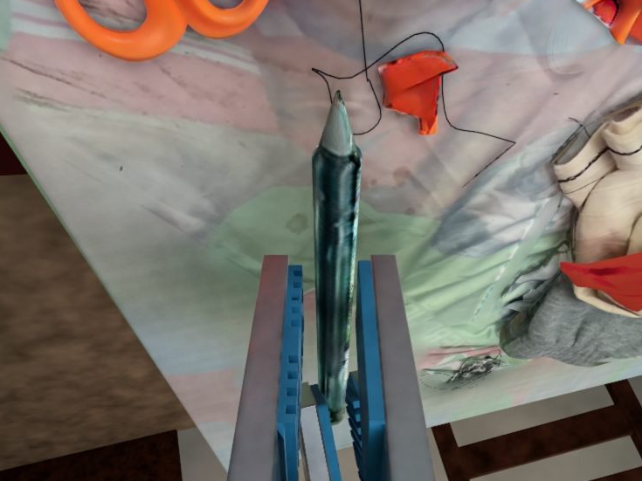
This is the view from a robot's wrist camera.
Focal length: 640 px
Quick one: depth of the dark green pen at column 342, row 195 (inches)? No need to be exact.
4 inches or so.
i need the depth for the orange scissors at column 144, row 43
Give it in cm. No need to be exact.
About 20 centimetres.
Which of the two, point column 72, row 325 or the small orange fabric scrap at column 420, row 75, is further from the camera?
The farther one is point column 72, row 325.
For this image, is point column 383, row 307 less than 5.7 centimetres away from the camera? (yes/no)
no
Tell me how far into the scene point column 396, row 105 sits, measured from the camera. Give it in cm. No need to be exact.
25 centimetres from the camera.
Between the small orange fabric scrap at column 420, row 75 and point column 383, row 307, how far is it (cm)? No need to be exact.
About 13 centimetres apart.
